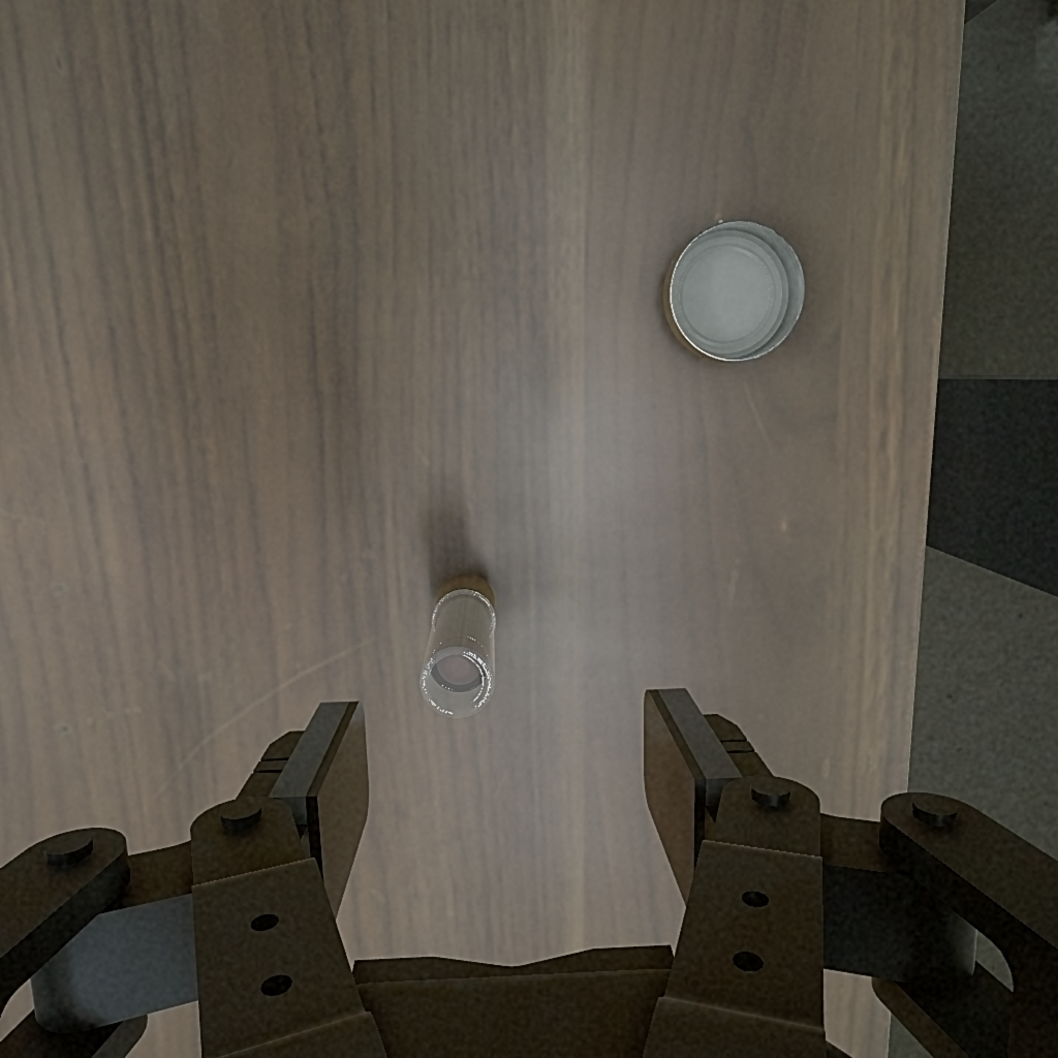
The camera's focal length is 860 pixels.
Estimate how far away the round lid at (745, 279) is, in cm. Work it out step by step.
Physical size ≈ 4.1 cm
Endpoints: (682, 343), (785, 240)
Size in pixels = √((785 - 682)² + (343 - 240)²) = 146 px
Depth = focal length · physical size / size in pixels = 860 · 4.1 / 146 = 24.2 cm
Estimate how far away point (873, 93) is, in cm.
24.8
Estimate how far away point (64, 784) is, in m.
0.274
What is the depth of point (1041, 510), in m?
0.577
